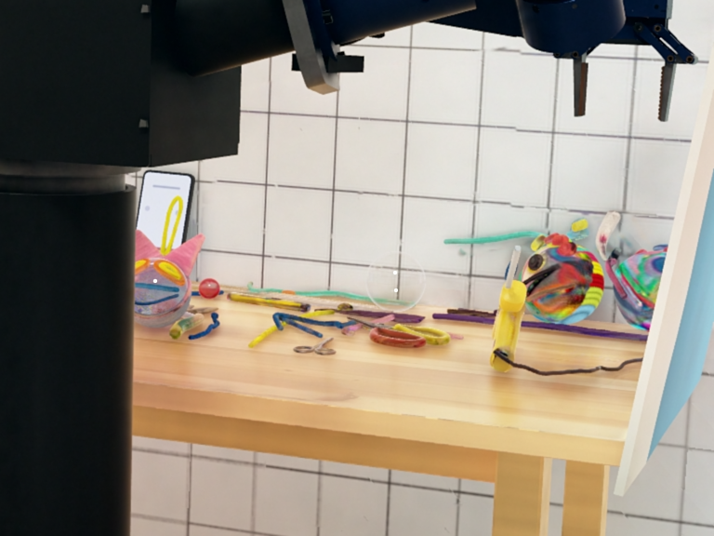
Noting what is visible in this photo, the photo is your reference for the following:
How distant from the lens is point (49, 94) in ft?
3.981

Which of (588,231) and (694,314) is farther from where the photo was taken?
(588,231)

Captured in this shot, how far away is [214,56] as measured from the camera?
1233 millimetres

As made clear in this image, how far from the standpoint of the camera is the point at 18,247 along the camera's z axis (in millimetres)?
1257

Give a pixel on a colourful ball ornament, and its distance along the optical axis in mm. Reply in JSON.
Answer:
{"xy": [557, 266], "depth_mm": 1948}

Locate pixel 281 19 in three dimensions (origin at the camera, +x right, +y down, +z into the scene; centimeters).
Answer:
(-6.0, -19.5, 121.5)

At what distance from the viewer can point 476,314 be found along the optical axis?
79.60 inches

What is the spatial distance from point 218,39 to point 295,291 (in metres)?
0.947

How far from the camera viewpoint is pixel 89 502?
1309 millimetres

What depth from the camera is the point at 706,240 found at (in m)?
1.581

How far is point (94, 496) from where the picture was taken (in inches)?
51.65

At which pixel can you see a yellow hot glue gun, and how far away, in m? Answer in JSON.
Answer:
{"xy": [501, 337], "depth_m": 1.707}

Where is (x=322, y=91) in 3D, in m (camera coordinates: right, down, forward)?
(-0.029, -0.145, 1.271)

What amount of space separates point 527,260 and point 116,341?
80.3cm

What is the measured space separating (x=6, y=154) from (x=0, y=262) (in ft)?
0.299

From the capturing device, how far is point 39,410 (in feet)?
4.193

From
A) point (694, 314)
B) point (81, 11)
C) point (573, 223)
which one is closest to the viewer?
point (81, 11)

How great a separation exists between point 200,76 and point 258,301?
0.807m

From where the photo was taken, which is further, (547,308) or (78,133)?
(547,308)
